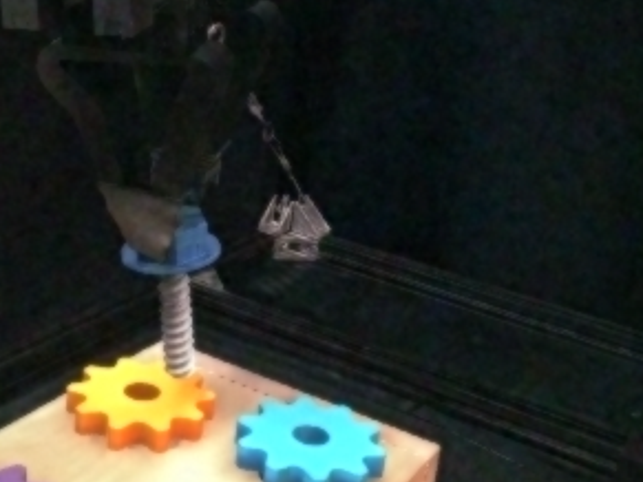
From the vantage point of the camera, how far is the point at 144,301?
0.742 meters

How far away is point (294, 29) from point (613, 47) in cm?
25.4

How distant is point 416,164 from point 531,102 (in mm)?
111

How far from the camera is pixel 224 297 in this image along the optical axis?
0.773 m

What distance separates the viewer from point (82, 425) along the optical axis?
0.368m

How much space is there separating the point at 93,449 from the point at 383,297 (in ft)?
1.673

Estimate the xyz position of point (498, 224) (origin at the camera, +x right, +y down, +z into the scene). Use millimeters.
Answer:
(144, -14, 880)

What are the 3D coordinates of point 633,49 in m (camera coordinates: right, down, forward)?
(0.224, -0.138, 0.774)

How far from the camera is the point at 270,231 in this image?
0.897m

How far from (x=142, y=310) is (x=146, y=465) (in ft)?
1.284

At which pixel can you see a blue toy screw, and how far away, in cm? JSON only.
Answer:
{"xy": [199, 250], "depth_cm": 35.4}

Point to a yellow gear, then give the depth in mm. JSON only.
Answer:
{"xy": [116, 403], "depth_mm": 375}

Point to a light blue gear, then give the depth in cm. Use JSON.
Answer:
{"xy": [264, 445], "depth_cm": 36.3}

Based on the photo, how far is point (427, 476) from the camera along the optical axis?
39.2cm

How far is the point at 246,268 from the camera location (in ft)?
2.828

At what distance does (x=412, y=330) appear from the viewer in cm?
80.4

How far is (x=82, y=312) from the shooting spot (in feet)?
2.332
